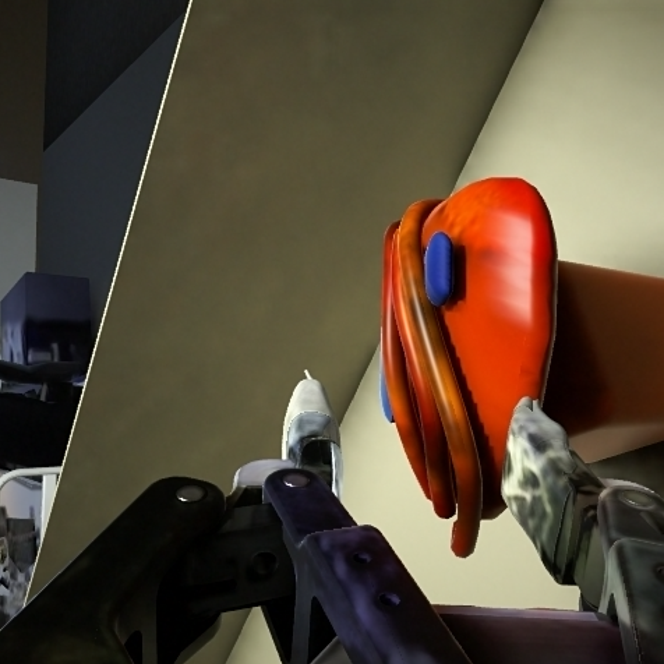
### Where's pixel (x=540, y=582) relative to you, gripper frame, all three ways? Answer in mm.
Right: 81 mm; down: 129 mm; forward: 102 mm.

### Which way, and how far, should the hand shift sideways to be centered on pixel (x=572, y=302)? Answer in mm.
Right: 53 mm.

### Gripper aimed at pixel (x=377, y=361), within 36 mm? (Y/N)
N.

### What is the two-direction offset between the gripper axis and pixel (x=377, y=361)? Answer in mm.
Right: 17 mm; down: 63 mm.

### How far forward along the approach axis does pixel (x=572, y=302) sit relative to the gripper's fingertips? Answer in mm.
33 mm.

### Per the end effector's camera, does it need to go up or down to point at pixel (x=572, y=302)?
Up.

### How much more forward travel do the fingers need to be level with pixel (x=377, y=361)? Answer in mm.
222 mm.

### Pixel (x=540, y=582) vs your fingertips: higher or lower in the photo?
Lower.

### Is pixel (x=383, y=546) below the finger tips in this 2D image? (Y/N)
Y.

